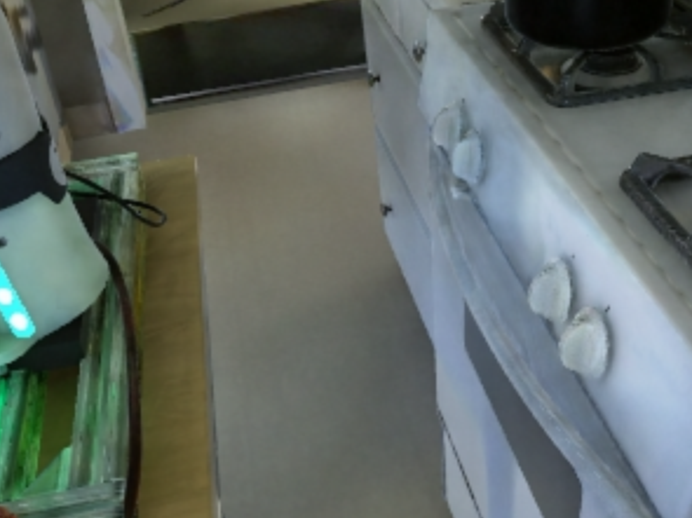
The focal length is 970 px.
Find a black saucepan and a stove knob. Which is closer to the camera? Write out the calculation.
Black saucepan: at (559, 10), depth ≈ 99.0 cm
Stove knob: at (552, 291), depth ≈ 82.9 cm
Compare the depths: 82.9 < 99.0
Closer to the camera: stove knob
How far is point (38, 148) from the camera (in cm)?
70.1
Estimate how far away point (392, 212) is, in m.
2.088
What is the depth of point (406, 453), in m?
1.840
